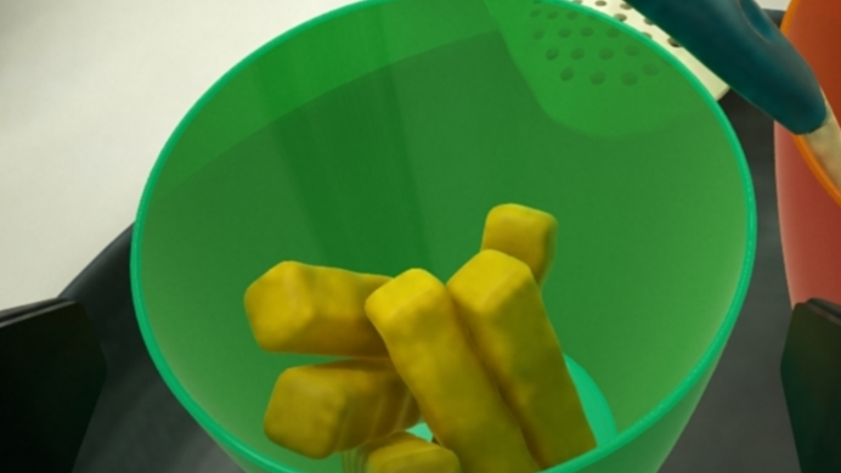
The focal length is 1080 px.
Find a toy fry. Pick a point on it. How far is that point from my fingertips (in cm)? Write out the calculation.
Where the fingertips would meet: at (440, 331), depth ~ 11.3 cm
Toy fry: at (306, 404), depth ~ 14.9 cm
Forward = object depth - fingertip depth = 14.9 - 11.3 = 3.6 cm
Right of the fingertips ~ -2.1 cm
Down from the fingertips ~ 1.7 cm
Total distance = sqrt(forward**2 + right**2 + down**2) = sqrt(3.6**2 + (-2.1)**2 + 1.7**2) = 4.5 cm
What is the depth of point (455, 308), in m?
0.16
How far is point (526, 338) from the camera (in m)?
0.16
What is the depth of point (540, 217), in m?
0.18
